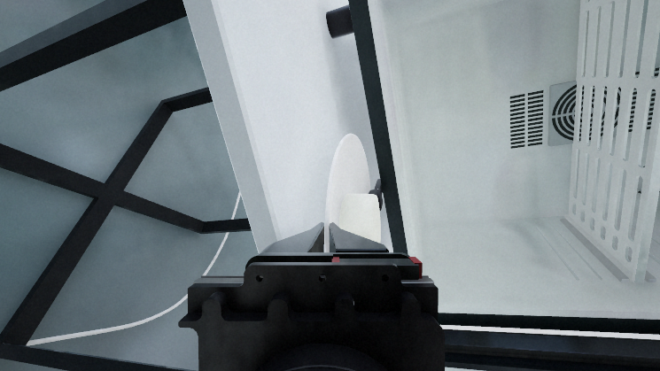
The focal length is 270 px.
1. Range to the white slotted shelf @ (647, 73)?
27.7cm
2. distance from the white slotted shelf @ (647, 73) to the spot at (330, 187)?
35.6cm
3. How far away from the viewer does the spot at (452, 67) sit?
44.1cm
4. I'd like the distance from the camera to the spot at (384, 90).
28.1cm
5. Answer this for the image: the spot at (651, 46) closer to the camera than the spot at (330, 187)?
No
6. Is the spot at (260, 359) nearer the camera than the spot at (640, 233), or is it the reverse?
The spot at (260, 359)
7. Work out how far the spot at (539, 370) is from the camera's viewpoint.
29.8cm
